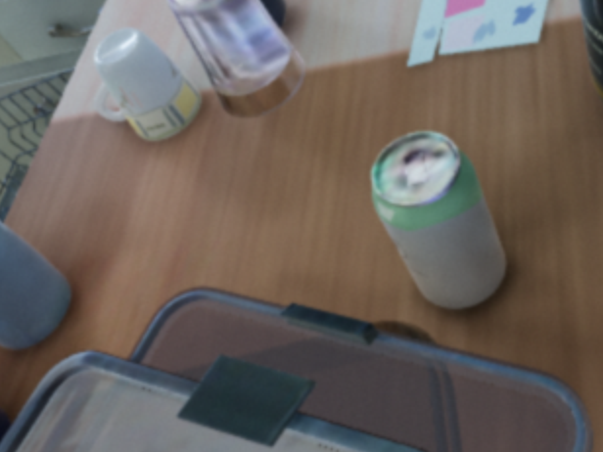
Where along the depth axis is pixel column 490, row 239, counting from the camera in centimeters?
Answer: about 47.5 centimetres
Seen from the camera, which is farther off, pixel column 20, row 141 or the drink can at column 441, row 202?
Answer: pixel column 20, row 141
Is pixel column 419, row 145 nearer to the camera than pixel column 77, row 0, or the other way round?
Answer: pixel column 419, row 145
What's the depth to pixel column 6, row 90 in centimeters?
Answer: about 144.8 centimetres
